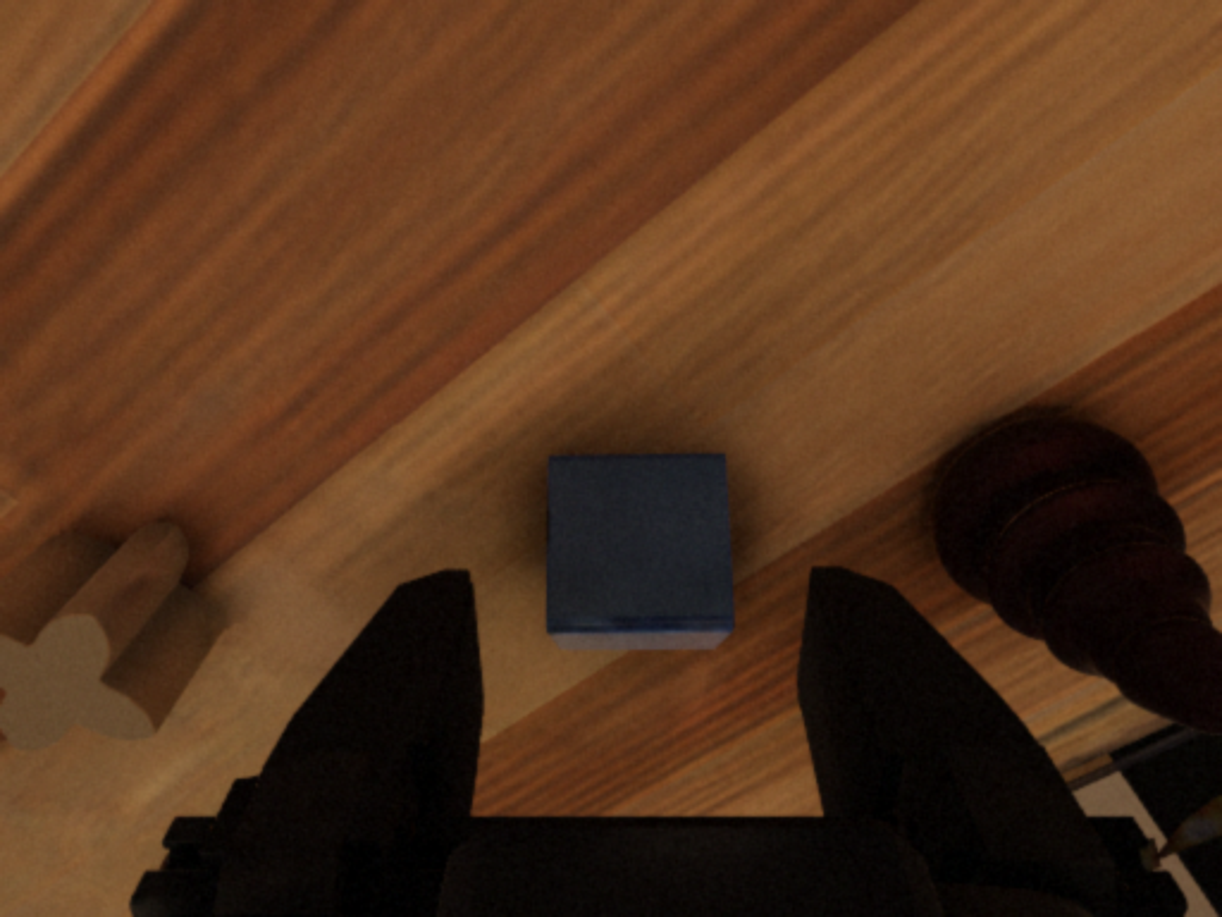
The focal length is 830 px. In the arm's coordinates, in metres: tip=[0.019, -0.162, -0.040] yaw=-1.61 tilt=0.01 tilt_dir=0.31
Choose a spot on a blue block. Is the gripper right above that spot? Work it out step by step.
Blue block: at (605, 512)
Spot straight below the gripper: (640, 604)
Offset right in the picture ≈ -0.006 m
Offset up in the picture ≈ 0.010 m
Picture right, in the arm's axes = (cos(yaw), sin(yaw)) = (cos(-1.61), sin(-1.61)) = (-0.039, -0.999)
Picture up, in the arm's axes = (-sin(yaw), cos(yaw)) = (0.999, -0.039)
Move = offset right · picture right + offset up · picture up = -0.006 · (-0.039, -0.999) + 0.010 · (0.999, -0.039) = (0.010, 0.006) m
Target = tip + move = (0.019, -0.162) + (0.010, 0.006) = (0.029, -0.156) m
Distance to move = √(0.010² + 0.006²) = 0.012 m
Lined up (within 0.02 m)? 0.012 < 0.02, so yes
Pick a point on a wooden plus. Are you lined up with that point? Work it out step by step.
Wooden plus: at (153, 631)
Spot straight below the gripper: (640, 604)
Offset right in the picture ≈ -0.081 m
Offset up in the picture ≈ -0.010 m
Picture right, in the arm's axes = (cos(yaw), sin(yaw)) = (cos(-1.61), sin(-1.61)) = (-0.039, -0.999)
Picture up, in the arm's axes = (-sin(yaw), cos(yaw)) = (0.999, -0.039)
Move = offset right · picture right + offset up · picture up = -0.081 · (-0.039, -0.999) + (-0.010) · (0.999, -0.039) = (-0.007, 0.081) m
Target = tip + move = (0.019, -0.162) + (-0.007, 0.081) = (0.012, -0.081) m
Distance to move = √((-0.007)² + 0.081²) = 0.081 m
Lined up (within 0.02 m)? 0.081 ≥ 0.02, so no
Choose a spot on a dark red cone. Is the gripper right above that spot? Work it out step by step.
Dark red cone: at (1037, 488)
Spot straight below the gripper: (640, 604)
Offset right in the picture ≈ 0.057 m
Offset up in the picture ≈ 0.019 m
Picture right, in the arm's axes = (cos(yaw), sin(yaw)) = (cos(-1.61), sin(-1.61)) = (-0.039, -0.999)
Picture up, in the arm's axes = (-sin(yaw), cos(yaw)) = (0.999, -0.039)
Move = offset right · picture right + offset up · picture up = 0.057 · (-0.039, -0.999) + 0.019 · (0.999, -0.039) = (0.017, -0.058) m
Target = tip + move = (0.019, -0.162) + (0.017, -0.058) = (0.036, -0.220) m
Distance to move = √(0.017² + (-0.058)²) = 0.060 m
Lined up (within 0.02 m)? 0.060 ≥ 0.02, so no
